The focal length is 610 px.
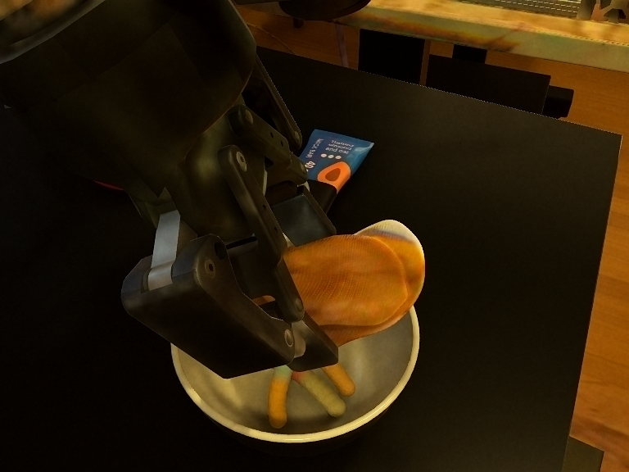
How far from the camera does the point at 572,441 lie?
0.613m

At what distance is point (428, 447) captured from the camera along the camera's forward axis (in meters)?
0.308

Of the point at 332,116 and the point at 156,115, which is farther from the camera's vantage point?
the point at 332,116

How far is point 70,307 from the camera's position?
37.1 centimetres

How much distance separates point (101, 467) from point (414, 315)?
17.2 cm

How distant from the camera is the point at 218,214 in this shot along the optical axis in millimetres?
197

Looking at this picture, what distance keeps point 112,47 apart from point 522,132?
1.341ft

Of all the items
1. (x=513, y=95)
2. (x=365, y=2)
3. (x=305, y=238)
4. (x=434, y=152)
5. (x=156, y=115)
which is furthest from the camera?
(x=513, y=95)

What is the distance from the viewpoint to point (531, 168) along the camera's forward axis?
0.464 metres

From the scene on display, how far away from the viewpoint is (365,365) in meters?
0.321

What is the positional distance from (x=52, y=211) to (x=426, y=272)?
10.47 inches

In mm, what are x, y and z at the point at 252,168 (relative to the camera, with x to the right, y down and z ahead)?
(-24, -26, 233)

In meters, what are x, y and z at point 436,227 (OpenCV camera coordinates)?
(0.084, -0.006, 0.419)

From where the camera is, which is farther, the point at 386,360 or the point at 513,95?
the point at 513,95

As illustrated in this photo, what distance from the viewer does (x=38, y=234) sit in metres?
0.416

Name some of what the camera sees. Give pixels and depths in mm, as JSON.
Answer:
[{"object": "gummy worm", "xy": [308, 380], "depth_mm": 314}]

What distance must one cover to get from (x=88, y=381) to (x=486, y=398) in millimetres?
218

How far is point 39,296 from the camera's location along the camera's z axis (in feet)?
1.239
